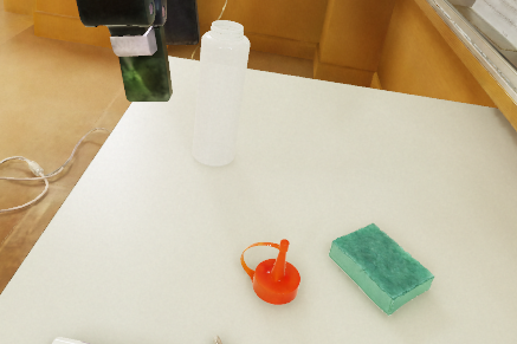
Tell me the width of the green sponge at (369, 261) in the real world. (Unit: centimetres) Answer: 8.2
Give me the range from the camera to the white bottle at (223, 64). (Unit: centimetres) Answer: 52.4
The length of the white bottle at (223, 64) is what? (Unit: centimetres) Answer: 17.1
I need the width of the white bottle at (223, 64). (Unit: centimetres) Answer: 5.0
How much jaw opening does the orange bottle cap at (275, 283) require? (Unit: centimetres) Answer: 4.0
